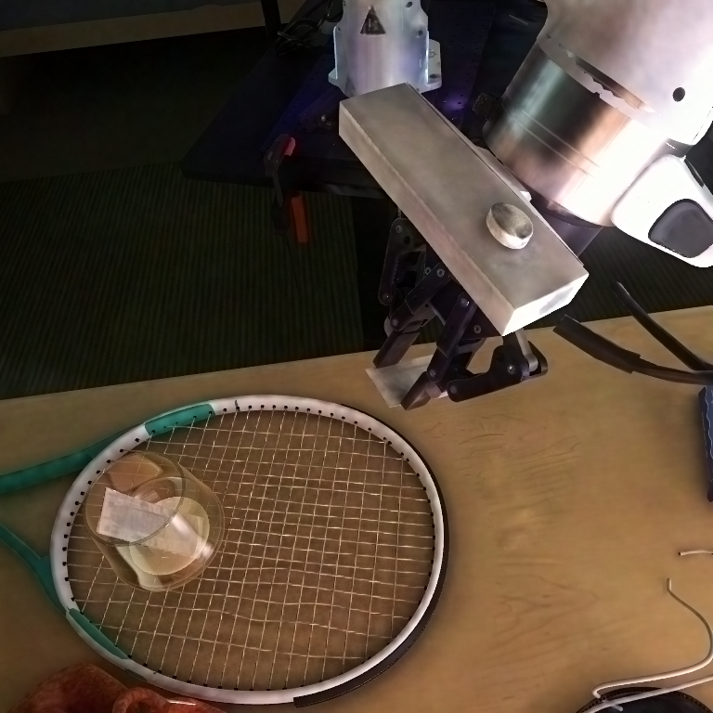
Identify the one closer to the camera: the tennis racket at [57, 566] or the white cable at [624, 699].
the white cable
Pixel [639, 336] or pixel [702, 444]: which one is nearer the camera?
pixel [702, 444]
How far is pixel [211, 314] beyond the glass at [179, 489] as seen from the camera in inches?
around 49 inches
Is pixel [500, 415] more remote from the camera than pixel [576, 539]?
yes
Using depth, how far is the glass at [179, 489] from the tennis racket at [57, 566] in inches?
around 5 inches
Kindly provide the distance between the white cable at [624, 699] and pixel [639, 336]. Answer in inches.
around 15 inches
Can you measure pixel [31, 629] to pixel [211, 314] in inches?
around 53 inches
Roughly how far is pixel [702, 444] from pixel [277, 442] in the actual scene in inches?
around 16 inches
